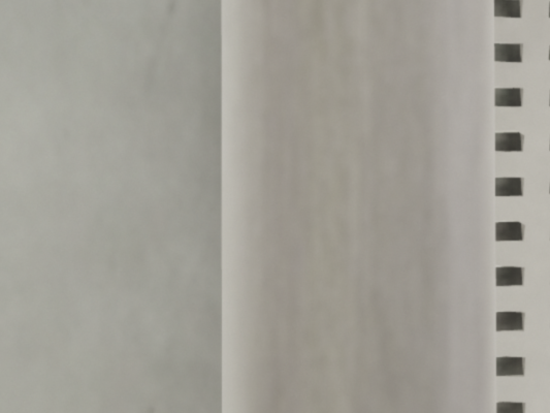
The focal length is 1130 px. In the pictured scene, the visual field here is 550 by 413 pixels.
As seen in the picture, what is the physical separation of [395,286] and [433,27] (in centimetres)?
1.5

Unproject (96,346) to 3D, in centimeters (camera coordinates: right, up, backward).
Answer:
(-2.8, -2.2, -17.8)

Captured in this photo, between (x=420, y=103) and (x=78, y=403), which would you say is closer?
(x=420, y=103)

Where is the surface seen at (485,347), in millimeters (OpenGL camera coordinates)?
(13, -9, -68)

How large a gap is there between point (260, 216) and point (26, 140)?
113 mm

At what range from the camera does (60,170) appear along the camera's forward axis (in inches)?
6.93

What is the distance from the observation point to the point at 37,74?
17.5 cm

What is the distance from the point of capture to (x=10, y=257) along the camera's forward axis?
0.18 m

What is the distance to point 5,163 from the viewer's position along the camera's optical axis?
0.17m

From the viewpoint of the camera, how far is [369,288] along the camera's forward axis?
0.213 feet

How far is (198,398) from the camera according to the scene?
0.594 ft

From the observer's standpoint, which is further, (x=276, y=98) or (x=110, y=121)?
(x=110, y=121)

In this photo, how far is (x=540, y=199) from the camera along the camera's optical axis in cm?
17.8

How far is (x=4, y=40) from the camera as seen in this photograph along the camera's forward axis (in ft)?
0.57

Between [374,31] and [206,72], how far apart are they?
0.379 ft

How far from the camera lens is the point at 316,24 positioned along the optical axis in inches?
2.59

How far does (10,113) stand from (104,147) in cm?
1.5

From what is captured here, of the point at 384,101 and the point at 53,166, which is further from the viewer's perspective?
the point at 53,166

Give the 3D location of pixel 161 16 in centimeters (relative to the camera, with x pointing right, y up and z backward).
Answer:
(-1.8, 3.0, -17.7)
